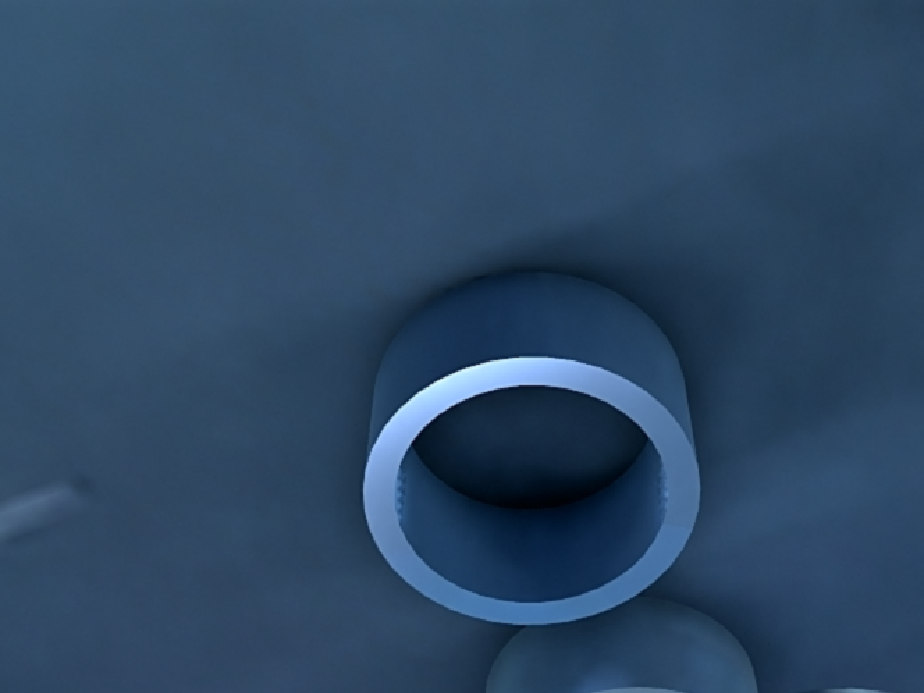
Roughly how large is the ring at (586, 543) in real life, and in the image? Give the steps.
Real span ≈ 2.6 cm
Edge pixels: (531, 272), (531, 624)
Span in the image = 624 − 272 = 352 px
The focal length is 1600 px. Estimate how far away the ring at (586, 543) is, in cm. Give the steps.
Depth = focal length × real span / span in the image = 1600 × 2.6 / 352 = 11.8 cm
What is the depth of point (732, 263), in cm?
11.4
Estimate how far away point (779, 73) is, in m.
0.105
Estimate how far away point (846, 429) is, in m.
0.122
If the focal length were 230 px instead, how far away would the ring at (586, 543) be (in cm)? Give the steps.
Depth = focal length × real span / span in the image = 230 × 2.6 / 352 = 1.7 cm
